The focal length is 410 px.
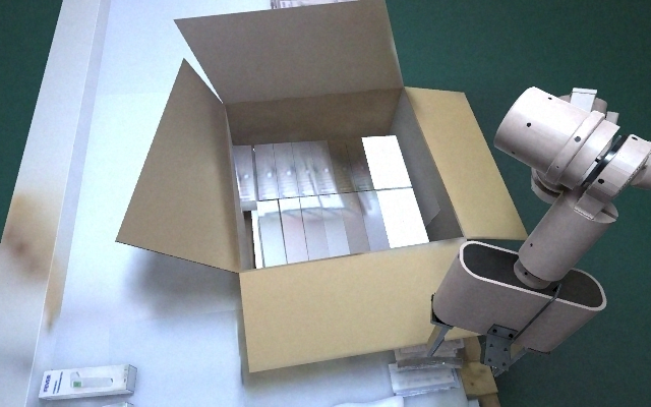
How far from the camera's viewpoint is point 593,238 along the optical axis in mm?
353

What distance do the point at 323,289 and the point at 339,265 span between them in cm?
5.1

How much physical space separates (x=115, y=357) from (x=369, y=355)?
1.716ft

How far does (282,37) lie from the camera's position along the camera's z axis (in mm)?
833

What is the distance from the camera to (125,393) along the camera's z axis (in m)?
0.791

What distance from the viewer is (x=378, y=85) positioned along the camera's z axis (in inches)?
37.10

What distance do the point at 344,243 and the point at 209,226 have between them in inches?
11.52

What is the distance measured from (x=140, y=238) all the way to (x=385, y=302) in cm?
42.0

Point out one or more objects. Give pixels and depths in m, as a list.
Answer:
- white rectangular block (414, 234): 0.893 m

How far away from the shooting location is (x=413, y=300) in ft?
2.404

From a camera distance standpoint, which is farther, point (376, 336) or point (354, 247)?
point (354, 247)

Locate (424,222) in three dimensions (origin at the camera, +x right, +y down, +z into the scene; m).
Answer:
(0.230, 0.044, 0.945)

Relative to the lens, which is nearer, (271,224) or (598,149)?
(598,149)

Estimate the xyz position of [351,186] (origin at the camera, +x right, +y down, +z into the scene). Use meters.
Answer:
(0.060, -0.039, 0.943)

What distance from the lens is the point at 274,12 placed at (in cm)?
80.5

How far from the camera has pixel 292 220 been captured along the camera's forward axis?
0.881m

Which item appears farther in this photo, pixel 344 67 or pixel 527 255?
pixel 344 67

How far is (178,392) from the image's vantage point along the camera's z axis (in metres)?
0.806
